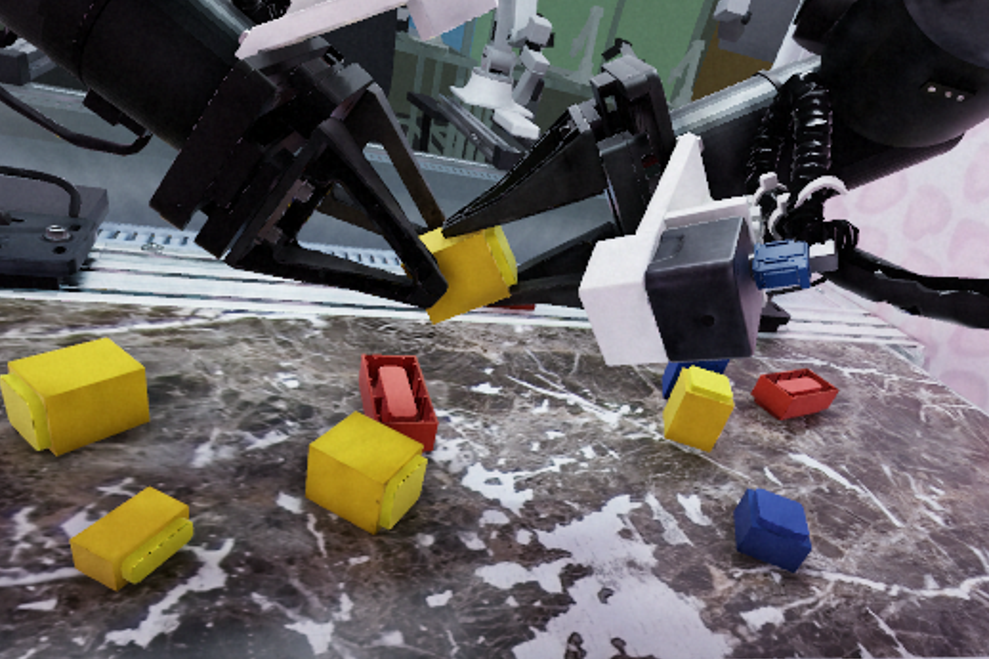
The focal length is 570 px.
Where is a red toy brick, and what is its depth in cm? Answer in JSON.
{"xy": [812, 390], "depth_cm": 45.4}
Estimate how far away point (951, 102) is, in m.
0.16
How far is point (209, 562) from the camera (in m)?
0.22
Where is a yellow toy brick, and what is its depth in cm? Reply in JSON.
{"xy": [363, 474], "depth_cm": 24.1}
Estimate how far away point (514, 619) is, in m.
0.24
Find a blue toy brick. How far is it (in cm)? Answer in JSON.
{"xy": [760, 530], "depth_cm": 29.5}
